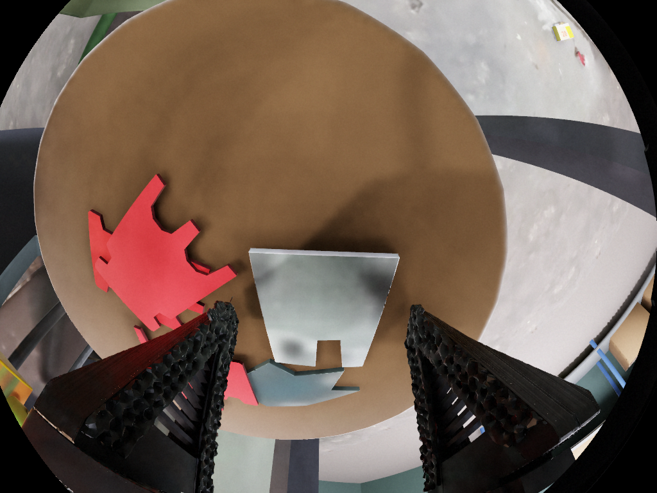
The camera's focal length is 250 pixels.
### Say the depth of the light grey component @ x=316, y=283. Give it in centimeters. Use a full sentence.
The light grey component @ x=316, y=283 lies at roughly 9 centimeters from the camera.

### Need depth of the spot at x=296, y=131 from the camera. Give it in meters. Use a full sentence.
The spot at x=296, y=131 is at a depth of 0.07 meters.

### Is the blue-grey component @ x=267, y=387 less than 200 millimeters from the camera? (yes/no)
yes

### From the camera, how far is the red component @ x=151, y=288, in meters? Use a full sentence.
The camera sees the red component @ x=151, y=288 at a depth of 0.09 meters.

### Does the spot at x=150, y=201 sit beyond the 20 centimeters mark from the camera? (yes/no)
no

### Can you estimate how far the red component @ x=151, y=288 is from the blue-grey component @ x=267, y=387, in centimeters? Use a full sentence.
As the crow flies, the blue-grey component @ x=267, y=387 to the red component @ x=151, y=288 is 9 centimeters.

